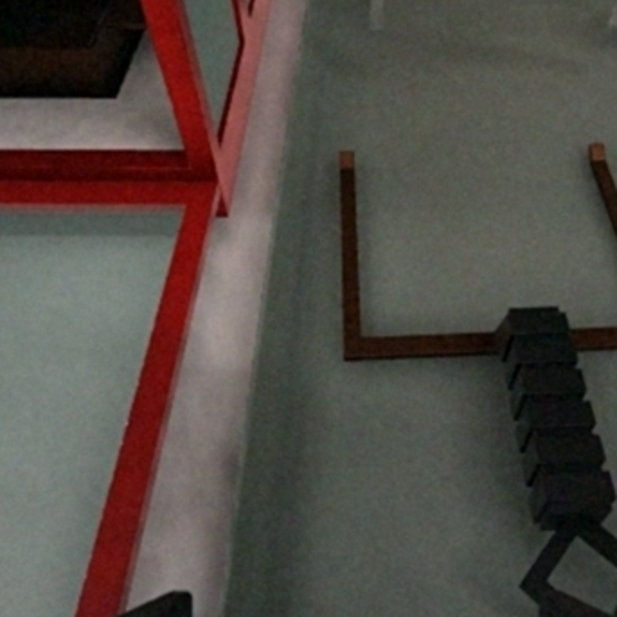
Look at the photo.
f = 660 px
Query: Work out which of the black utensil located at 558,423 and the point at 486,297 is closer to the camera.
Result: black utensil located at 558,423
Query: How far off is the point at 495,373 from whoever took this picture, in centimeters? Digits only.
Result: 18.0
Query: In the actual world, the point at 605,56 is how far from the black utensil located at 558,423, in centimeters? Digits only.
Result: 18.5
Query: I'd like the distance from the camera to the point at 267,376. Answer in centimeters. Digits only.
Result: 17.1
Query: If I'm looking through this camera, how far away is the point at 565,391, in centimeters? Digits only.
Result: 14.1
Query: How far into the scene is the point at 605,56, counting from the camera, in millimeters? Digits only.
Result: 251
